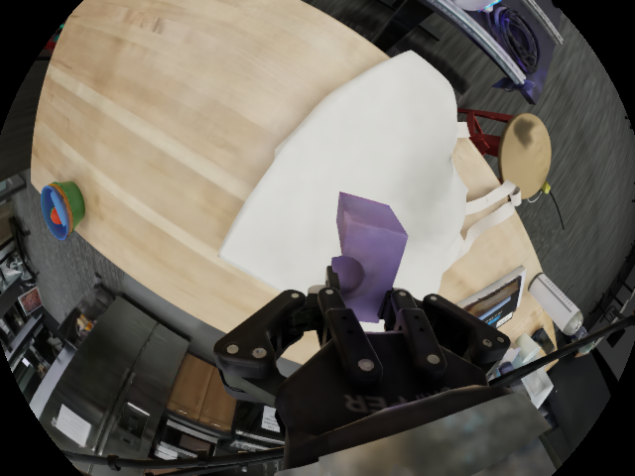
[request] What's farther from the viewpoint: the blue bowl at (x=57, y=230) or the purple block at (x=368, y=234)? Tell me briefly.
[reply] The blue bowl is deeper.
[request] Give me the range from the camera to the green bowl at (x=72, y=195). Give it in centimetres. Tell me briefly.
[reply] Around 26.3 centimetres.
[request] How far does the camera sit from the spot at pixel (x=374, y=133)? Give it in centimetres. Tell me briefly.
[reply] About 24.1 centimetres from the camera.
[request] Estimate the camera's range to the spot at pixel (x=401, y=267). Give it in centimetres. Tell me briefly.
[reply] Roughly 26.5 centimetres from the viewpoint.
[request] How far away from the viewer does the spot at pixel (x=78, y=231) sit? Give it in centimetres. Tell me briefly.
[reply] It's about 33.2 centimetres away.
